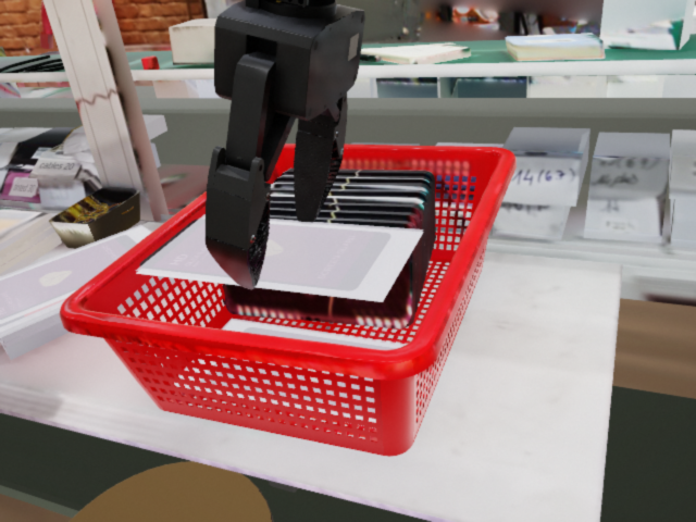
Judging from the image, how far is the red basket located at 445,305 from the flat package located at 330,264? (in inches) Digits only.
3
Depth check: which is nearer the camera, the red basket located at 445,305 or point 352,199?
red basket located at 445,305
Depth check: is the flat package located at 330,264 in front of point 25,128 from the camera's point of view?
yes
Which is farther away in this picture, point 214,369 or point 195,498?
point 195,498
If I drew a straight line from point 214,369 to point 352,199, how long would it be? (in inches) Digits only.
8
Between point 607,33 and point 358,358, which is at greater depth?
point 607,33
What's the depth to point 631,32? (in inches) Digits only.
23
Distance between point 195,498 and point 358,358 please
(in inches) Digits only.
23
